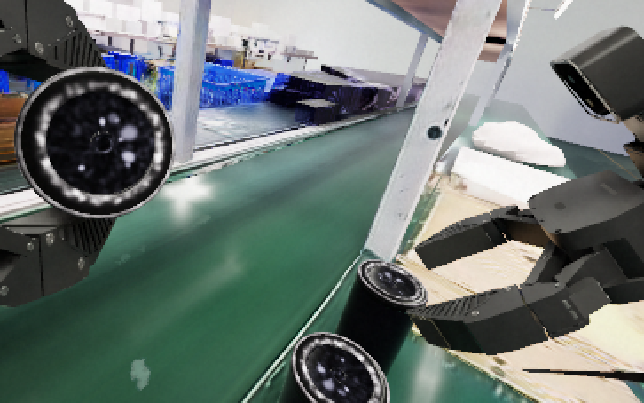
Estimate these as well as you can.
**Question:** the depth at the white bag at x=520, y=146 (centimeters)? Answer in a sentence.
**Answer:** The camera is 154.2 cm from the white bag at x=520, y=146.

**Question:** Of the spot at x=607, y=94 and the spot at x=510, y=375, which has the smaller depth? Answer in a sentence.
**Answer:** The spot at x=607, y=94 is the nearer one.

**Question:** As seen in the photo, which lies farther from the camera: the spot at x=68, y=277 or the spot at x=297, y=226? Answer in a sentence.
**Answer:** The spot at x=297, y=226, it's more distant.

**Question:** Estimate how far from the lens the spot at x=80, y=265 is. [centimeters] Tell me briefly.
**Answer:** 12.7 cm, roughly.

**Question:** Please tell me the depth of the spot at x=263, y=357 as seen from the camera. [centimeters] Answer in a sentence.
**Answer:** The depth is 33.9 cm.

